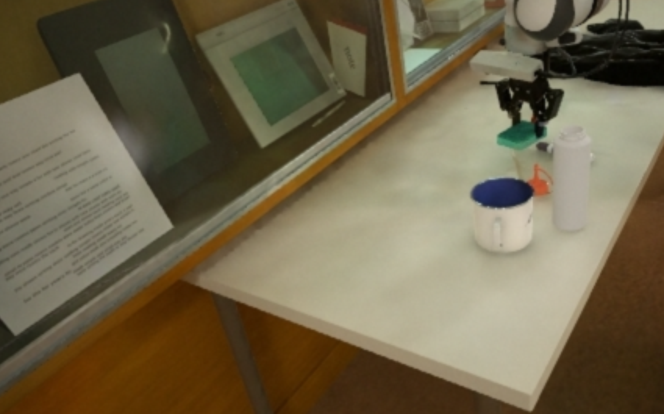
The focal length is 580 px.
The camera sees the white bottle seen at (566, 216) at a depth of 903 mm.
Looking at point (497, 386) and point (380, 252), the one further back is point (380, 252).
The picture puts point (107, 397) at a depth of 1093 mm.
In this image, the depth of point (556, 108) is roughly 1077 mm.
From the viewpoint of this photo, point (280, 252) is 1018 mm away.
The distance between the lens and point (344, 135) is 1146 mm.
Judging by eye, point (481, 150) is 1216 mm from the camera.
